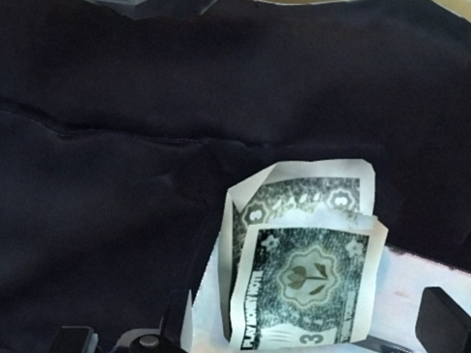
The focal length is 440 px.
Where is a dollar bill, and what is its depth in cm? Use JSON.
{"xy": [320, 261], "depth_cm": 19.2}
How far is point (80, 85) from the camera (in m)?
0.171
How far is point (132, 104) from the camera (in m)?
0.173
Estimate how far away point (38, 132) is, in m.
0.182
